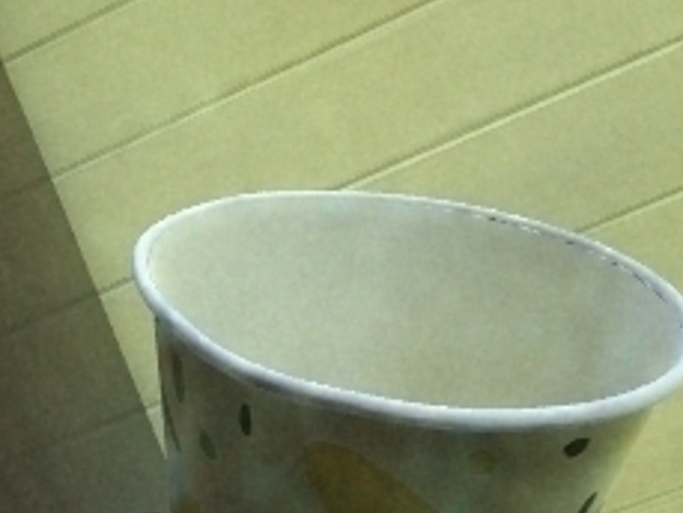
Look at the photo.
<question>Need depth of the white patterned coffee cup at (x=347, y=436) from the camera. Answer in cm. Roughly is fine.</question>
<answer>It's about 10 cm away.</answer>
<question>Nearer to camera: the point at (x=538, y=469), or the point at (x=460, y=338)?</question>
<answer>That's the point at (x=538, y=469).</answer>
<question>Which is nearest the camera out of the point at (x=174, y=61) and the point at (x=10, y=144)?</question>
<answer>the point at (x=10, y=144)</answer>
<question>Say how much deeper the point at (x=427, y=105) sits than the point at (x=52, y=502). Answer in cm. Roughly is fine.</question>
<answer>24 cm farther.</answer>
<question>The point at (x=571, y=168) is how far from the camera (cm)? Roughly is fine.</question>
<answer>The camera is 53 cm from the point at (x=571, y=168).</answer>
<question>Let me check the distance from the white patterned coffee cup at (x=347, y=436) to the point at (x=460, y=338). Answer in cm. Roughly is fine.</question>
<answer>My estimate is 8 cm.</answer>
